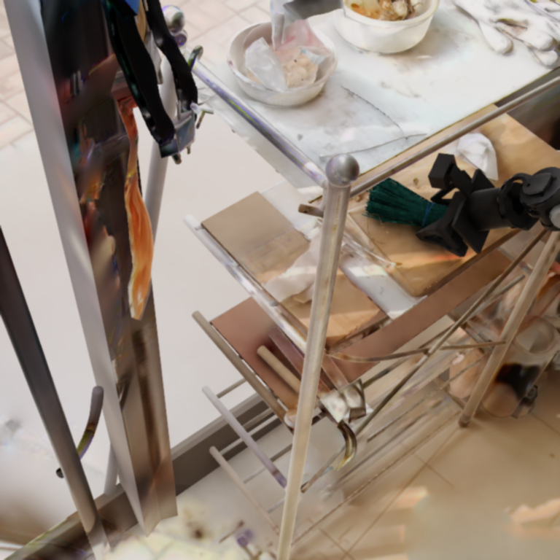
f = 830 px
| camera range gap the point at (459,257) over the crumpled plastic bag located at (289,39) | 26.9cm |
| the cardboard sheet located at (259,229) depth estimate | 125.1cm |
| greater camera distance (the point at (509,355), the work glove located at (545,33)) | the point at (509,355) |
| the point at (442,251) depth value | 123.2cm |
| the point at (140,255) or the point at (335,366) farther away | the point at (335,366) |
